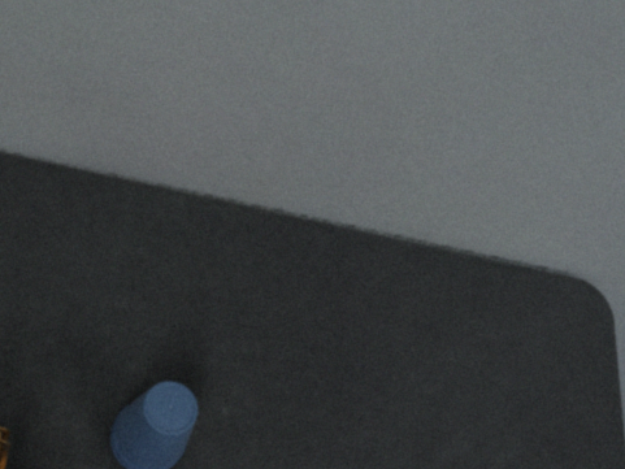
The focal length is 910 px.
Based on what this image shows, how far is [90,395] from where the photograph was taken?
3.329ft

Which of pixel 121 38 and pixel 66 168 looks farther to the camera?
pixel 66 168

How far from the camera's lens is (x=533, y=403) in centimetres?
121.5

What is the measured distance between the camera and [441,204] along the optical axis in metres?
1.200

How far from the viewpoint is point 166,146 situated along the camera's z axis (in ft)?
3.617

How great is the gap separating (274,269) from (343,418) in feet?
0.687

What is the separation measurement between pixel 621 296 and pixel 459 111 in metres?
0.550

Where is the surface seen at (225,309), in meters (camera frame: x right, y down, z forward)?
(-0.108, 0.094, 1.121)

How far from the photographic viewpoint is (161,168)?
1.145 meters

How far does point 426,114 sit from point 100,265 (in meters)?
0.420

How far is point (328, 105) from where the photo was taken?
102.5cm

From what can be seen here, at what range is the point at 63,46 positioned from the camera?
3.114 feet

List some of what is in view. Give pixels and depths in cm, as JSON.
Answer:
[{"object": "blue cup", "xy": [157, 411], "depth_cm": 90.3}]

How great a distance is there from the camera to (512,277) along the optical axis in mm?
1294

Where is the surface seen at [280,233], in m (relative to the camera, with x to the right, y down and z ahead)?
(-0.043, -0.001, 1.196)

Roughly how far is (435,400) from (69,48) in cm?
61.5
